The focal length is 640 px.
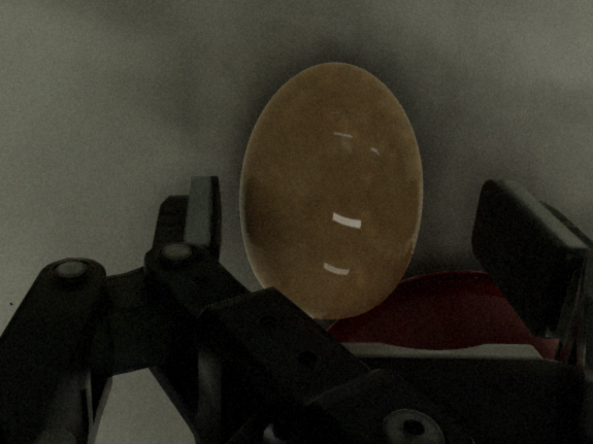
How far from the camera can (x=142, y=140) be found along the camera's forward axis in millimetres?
172

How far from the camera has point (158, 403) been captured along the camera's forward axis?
217mm

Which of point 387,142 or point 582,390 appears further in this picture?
point 387,142

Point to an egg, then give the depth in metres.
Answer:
(360, 214), 0.141 metres

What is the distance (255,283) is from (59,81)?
83 millimetres

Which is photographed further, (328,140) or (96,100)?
(96,100)

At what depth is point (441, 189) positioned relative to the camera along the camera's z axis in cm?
19.1

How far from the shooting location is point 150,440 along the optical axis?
22.4 centimetres

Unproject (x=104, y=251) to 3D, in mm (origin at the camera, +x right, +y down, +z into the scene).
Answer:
(-57, 9, 187)

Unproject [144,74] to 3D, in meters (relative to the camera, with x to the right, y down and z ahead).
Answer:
(-0.040, -0.039, 0.163)

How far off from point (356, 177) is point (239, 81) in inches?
1.90

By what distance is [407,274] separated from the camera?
0.204m

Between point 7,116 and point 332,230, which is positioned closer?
point 332,230

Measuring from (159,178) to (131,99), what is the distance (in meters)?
0.024

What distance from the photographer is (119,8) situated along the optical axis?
15.5 cm

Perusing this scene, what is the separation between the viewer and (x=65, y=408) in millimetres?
87

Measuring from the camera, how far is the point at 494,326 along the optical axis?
0.598 ft

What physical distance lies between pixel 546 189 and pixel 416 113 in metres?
0.047
